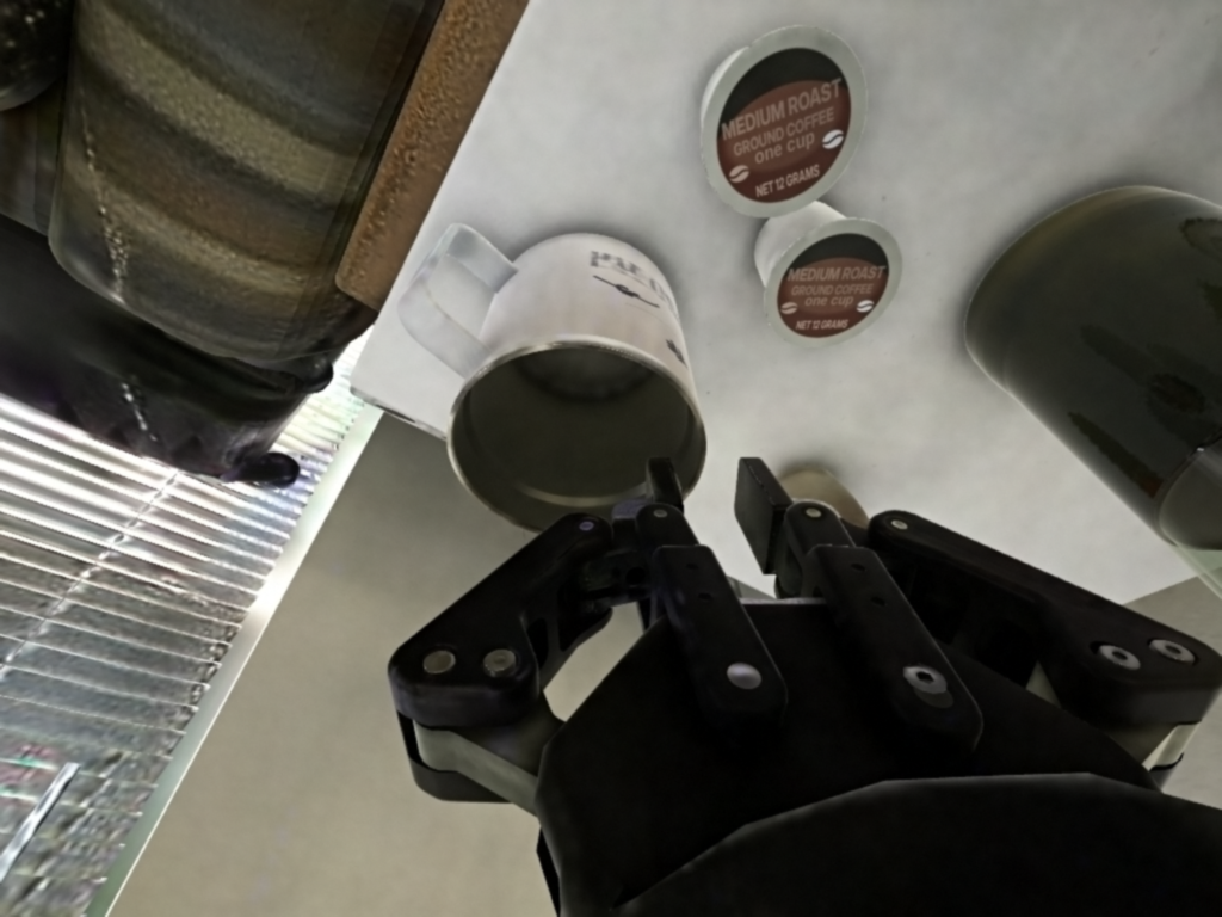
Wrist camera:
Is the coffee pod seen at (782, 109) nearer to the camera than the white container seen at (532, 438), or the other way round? coffee pod
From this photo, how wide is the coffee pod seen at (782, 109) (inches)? 2.0
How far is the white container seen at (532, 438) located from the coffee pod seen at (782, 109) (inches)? 6.0
